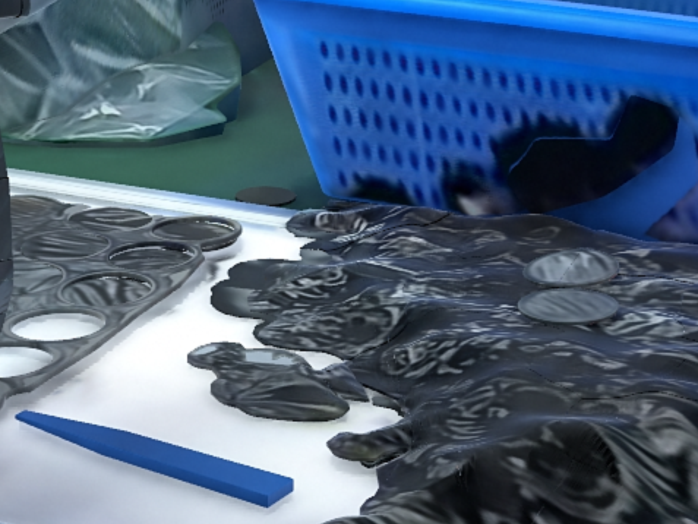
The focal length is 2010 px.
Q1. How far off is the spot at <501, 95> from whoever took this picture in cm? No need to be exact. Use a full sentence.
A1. The camera sees the spot at <501, 95> at a depth of 90 cm.

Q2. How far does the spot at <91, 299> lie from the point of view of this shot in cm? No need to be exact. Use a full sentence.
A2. The depth of the spot at <91, 299> is 82 cm.

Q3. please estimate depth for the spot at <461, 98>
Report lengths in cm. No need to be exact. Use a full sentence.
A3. The camera is separated from the spot at <461, 98> by 91 cm.

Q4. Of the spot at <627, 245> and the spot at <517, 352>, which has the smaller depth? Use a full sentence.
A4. For the spot at <627, 245> versus the spot at <517, 352>, closer to the camera is the spot at <517, 352>.

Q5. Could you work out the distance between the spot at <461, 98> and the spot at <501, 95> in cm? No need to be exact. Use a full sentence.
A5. The direct distance between the spot at <461, 98> and the spot at <501, 95> works out to 2 cm.

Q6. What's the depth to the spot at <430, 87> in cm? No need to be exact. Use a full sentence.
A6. The range from the camera to the spot at <430, 87> is 91 cm.

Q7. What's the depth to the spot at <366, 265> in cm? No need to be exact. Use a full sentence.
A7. The distance between the lens and the spot at <366, 265> is 84 cm.

